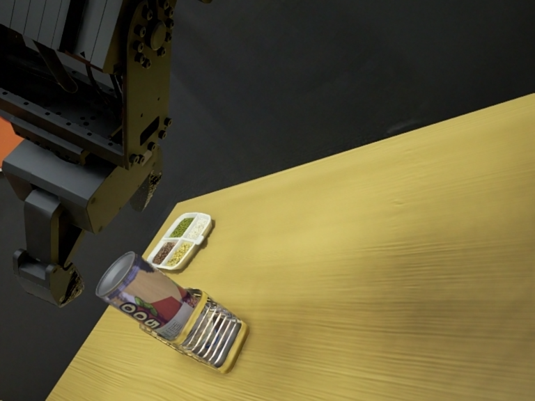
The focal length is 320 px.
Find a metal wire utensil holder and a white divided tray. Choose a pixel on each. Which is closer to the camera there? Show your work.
Metal wire utensil holder: pixel (215, 358), depth ≈ 46.7 cm
White divided tray: pixel (182, 229), depth ≈ 81.6 cm
Compare the depths: 46.7 < 81.6
Answer: metal wire utensil holder
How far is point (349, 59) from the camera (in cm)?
109.8
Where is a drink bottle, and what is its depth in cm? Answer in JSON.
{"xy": [139, 293], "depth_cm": 37.8}
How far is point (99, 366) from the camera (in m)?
0.65
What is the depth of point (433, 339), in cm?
31.7
